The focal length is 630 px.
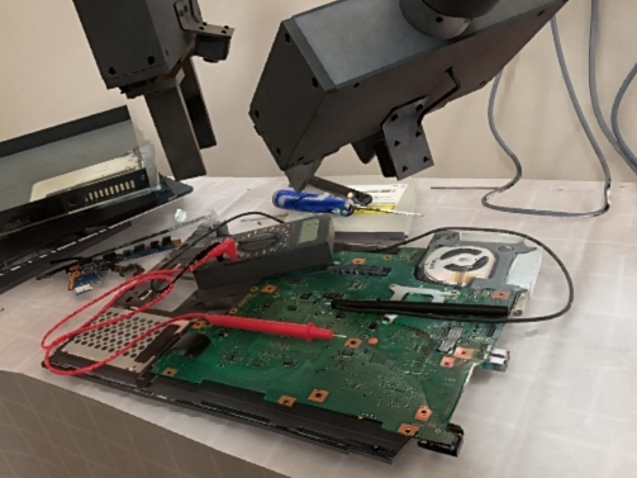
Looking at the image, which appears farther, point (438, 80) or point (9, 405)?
point (9, 405)

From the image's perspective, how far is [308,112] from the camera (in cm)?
31.6

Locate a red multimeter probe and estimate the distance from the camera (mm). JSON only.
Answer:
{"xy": [255, 326], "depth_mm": 463}

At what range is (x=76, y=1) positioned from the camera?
362mm

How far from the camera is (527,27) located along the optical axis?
36.8cm

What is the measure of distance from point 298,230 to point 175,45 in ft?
0.685

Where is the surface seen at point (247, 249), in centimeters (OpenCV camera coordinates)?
(-6.3, 0.9, 54.8)

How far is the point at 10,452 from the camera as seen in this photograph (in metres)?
0.592

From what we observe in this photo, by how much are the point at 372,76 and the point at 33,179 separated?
55.5 cm

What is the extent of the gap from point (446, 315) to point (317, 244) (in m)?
0.124

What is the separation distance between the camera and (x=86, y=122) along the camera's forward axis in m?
0.864

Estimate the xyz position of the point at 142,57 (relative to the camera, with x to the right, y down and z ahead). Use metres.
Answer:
(-0.109, -0.112, 0.379)

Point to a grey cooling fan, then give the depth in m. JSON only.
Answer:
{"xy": [464, 269], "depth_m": 0.505}

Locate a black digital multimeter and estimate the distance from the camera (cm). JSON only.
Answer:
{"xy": [285, 258], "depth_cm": 52.9}

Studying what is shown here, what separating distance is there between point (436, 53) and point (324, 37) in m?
0.059

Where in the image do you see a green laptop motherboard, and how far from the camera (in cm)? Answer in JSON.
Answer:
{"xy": [352, 375], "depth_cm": 40.7}

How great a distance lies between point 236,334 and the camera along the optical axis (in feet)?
1.536

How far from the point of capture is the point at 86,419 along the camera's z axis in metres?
0.484

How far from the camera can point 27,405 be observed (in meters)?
0.528

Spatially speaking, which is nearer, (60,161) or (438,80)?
(438,80)

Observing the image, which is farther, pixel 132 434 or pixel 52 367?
pixel 52 367
